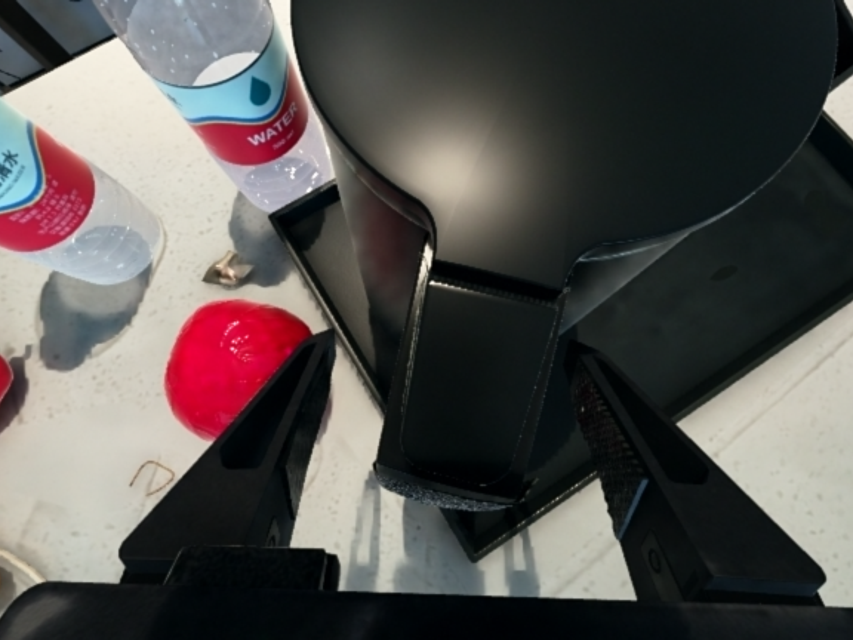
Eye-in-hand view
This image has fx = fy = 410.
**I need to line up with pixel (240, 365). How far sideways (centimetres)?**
left by 8.9cm

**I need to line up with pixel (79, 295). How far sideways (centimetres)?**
left by 23.4cm

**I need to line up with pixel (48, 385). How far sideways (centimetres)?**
left by 24.2cm

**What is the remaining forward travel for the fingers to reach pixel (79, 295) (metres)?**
0.135m

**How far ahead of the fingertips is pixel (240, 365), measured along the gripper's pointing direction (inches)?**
1.8in

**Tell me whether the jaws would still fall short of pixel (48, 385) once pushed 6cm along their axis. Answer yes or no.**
yes

